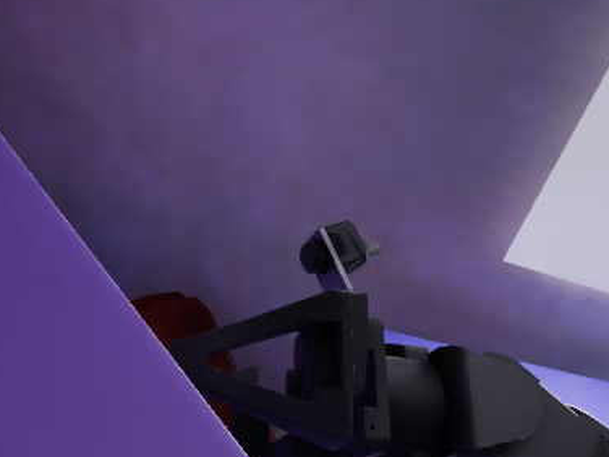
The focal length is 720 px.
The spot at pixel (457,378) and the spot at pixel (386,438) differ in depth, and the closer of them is the spot at pixel (386,438).
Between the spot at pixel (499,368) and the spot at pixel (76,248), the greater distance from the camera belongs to the spot at pixel (499,368).
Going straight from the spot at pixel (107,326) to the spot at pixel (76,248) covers 4.0cm.
